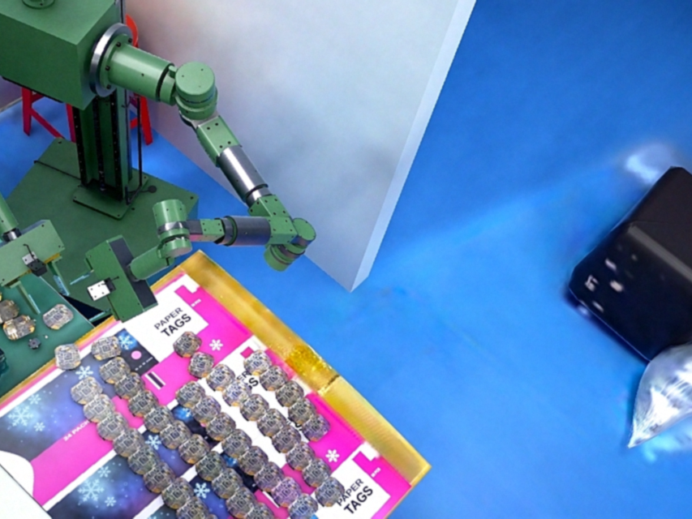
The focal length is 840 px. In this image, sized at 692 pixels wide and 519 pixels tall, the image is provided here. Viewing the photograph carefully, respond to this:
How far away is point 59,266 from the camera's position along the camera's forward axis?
254.3 cm

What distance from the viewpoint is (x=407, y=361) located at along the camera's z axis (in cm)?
287.3

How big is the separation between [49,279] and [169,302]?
0.80m

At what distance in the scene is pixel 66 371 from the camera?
175.7 centimetres

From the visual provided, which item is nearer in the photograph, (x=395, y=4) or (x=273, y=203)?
(x=273, y=203)

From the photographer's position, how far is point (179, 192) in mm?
2767

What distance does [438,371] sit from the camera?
9.430 ft

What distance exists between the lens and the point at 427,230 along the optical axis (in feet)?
10.47

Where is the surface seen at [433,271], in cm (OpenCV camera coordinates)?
(32.2, 4.3, 309.6)

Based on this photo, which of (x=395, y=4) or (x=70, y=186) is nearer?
(x=395, y=4)

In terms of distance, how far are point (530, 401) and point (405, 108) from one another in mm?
1197

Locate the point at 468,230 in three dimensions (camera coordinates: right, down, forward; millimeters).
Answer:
(470, -111, 3229)

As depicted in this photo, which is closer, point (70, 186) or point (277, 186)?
point (70, 186)

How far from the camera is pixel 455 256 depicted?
3151mm

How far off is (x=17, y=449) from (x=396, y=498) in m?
0.75

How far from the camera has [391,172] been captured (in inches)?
95.37

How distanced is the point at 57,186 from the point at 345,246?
0.94 metres

